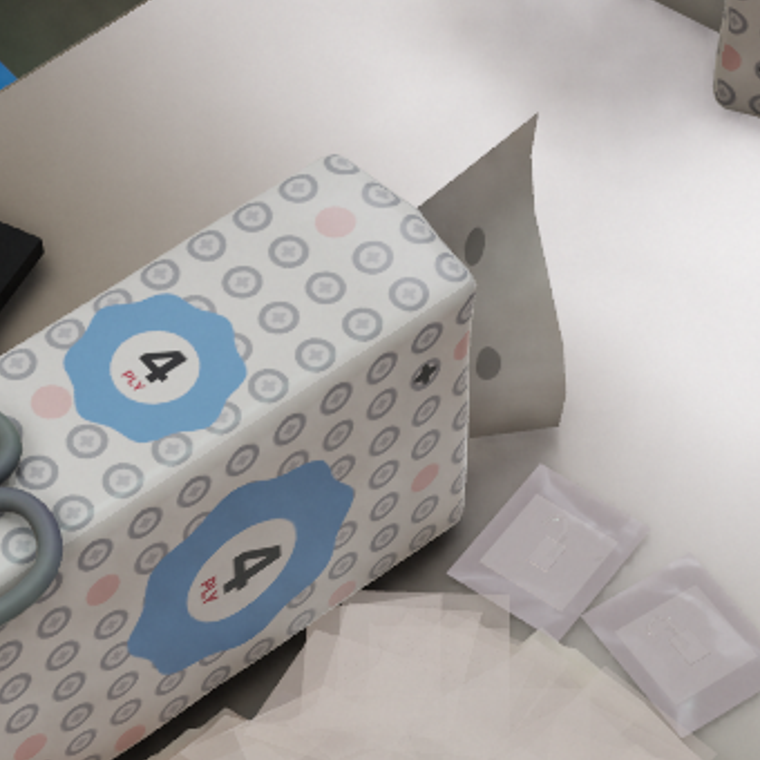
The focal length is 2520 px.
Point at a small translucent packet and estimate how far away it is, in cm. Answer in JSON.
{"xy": [542, 571], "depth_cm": 100.0}
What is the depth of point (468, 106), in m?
1.136
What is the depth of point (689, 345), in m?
1.064
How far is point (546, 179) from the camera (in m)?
1.113
